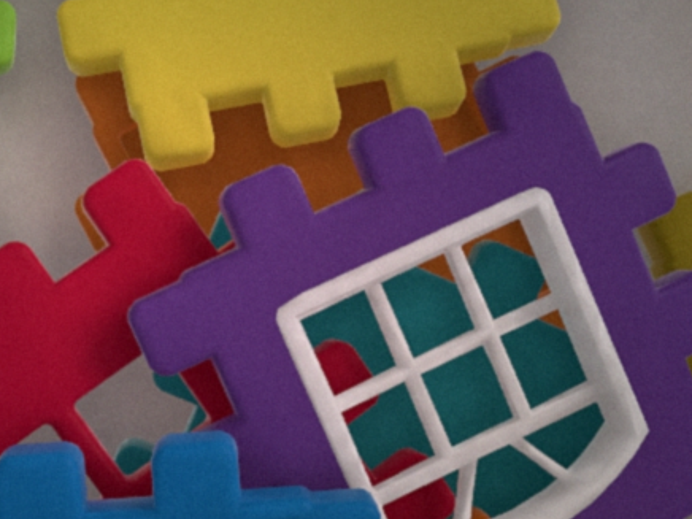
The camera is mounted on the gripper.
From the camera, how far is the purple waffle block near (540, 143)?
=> Roughly 12.1 cm.
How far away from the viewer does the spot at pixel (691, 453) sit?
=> Roughly 12.5 cm.
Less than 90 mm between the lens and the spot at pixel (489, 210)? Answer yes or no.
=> No.
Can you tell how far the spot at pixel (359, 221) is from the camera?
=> Roughly 11.7 cm.
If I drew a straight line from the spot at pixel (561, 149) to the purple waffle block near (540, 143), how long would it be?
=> Roughly 0.2 cm.
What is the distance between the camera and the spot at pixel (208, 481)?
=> Roughly 10.8 cm.
